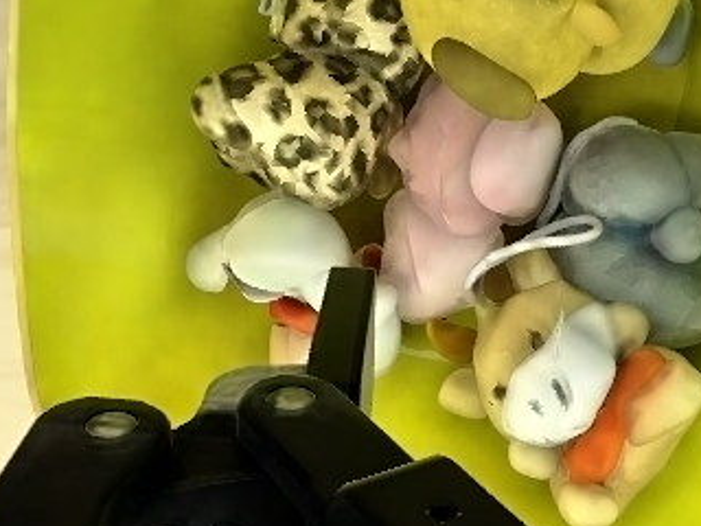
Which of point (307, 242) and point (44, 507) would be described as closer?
point (44, 507)

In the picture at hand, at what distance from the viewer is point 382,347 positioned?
275 mm

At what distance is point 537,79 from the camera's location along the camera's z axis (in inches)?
9.38

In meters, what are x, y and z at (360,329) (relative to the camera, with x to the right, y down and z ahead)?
(0.001, 0.009, 0.141)

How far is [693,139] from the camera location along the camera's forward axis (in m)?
0.27

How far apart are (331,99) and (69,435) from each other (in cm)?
15.2

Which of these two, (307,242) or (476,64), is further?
(307,242)

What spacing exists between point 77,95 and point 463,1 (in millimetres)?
85

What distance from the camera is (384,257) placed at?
28.6cm

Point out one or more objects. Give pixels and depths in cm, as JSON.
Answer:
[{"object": "tan plush toy", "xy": [601, 375], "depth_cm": 25.2}, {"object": "pink plush animal", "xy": [454, 191], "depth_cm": 26.6}, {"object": "plush leopard", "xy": [345, 104], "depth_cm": 25.6}]

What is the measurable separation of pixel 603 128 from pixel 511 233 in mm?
46

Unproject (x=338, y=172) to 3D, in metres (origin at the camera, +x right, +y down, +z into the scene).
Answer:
(-0.003, -0.021, 0.261)

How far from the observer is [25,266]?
237 mm

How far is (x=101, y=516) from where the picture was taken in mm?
103

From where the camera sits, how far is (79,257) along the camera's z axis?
25.8cm

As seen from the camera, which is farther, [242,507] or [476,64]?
[476,64]

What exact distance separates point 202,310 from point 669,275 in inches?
4.76

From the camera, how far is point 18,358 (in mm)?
343
